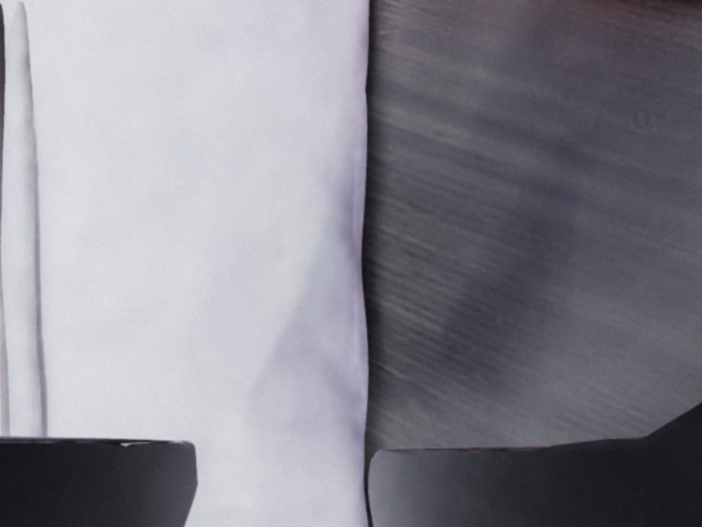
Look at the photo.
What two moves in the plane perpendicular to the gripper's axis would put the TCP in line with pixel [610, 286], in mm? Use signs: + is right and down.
+81, -22
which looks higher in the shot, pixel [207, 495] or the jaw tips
the jaw tips
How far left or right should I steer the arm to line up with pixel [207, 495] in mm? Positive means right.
-24
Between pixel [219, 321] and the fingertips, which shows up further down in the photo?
the fingertips
